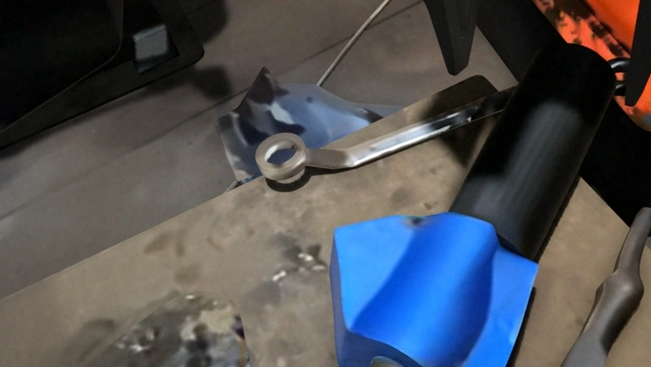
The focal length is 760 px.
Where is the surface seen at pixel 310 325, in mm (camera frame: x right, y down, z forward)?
(-7, 65, 351)

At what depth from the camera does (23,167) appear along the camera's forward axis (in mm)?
794

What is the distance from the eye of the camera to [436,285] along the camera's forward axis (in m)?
0.291

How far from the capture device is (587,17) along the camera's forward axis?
501mm

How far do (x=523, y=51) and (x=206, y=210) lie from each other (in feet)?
1.203

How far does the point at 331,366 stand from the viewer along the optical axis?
336 mm

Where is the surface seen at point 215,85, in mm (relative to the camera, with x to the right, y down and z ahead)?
(-118, -105, 810)

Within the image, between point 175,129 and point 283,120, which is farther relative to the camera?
point 175,129

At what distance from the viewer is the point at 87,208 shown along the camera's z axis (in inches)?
28.90

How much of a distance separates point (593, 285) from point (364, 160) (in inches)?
5.21

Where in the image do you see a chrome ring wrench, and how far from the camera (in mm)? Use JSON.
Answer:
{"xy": [482, 107], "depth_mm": 406}

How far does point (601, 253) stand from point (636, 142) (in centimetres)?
18.8

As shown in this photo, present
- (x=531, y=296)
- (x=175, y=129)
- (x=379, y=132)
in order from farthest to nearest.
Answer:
(x=175, y=129), (x=379, y=132), (x=531, y=296)

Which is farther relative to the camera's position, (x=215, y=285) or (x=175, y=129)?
(x=175, y=129)

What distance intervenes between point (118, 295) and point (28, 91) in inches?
16.52

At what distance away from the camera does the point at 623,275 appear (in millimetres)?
322

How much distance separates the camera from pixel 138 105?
32.15 inches

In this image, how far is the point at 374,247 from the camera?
315 mm
